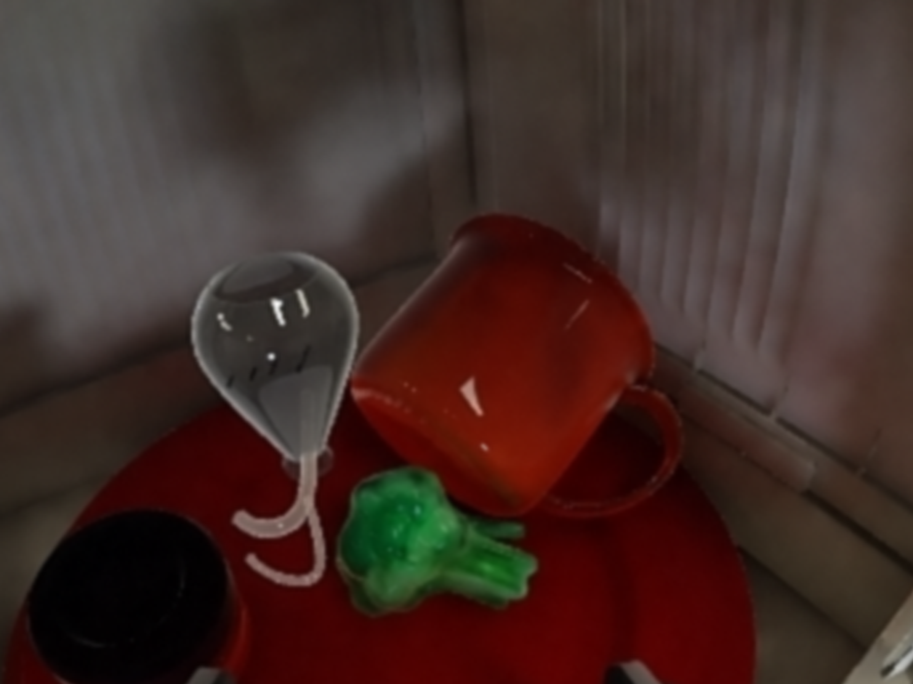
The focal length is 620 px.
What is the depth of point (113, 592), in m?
0.163
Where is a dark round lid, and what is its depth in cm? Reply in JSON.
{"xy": [123, 581], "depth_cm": 16.6}
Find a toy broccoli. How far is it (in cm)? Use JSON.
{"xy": [397, 565], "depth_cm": 17.1}
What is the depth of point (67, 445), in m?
0.259
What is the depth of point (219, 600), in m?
0.157
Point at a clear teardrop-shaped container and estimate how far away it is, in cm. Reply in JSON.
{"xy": [262, 328], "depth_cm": 19.9}
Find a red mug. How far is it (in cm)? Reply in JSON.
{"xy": [501, 371], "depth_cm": 17.6}
